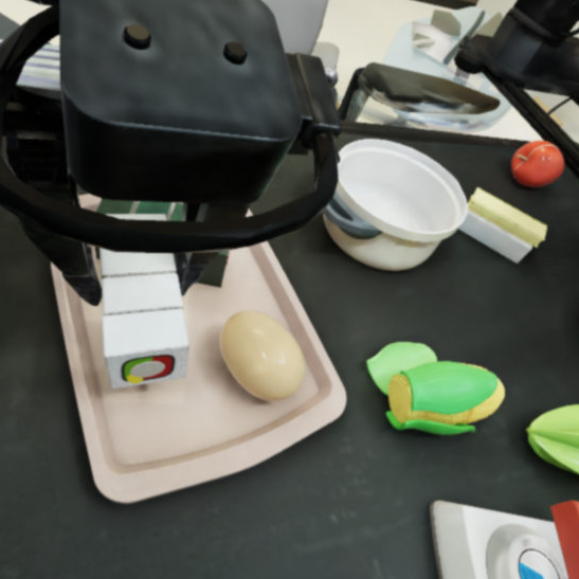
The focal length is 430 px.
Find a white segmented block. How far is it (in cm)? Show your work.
Position in the image: (125, 287)
Endpoints: (102, 297), (179, 289)
Apparent span = √((179 − 102)² + (297 − 289)²) = 77 px
True span ≈ 3.6 cm
Distance = focal length × true span / apparent span = 430 × 3.6 / 77 = 20.1 cm
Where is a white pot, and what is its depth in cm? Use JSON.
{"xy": [410, 202], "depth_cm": 41.9}
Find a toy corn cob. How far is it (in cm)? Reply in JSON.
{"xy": [435, 429], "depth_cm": 26.1}
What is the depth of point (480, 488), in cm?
27.0
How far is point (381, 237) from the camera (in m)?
0.334
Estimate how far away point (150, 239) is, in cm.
6.9
